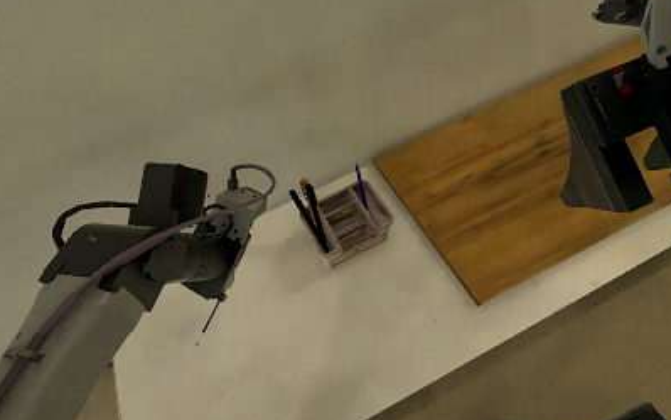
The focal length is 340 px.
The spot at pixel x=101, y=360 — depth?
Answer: 0.244m.
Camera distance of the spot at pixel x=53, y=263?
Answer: 0.253m.
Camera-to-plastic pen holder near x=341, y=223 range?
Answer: 0.635m.
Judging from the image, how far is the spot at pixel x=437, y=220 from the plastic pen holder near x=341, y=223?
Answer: 0.178m.
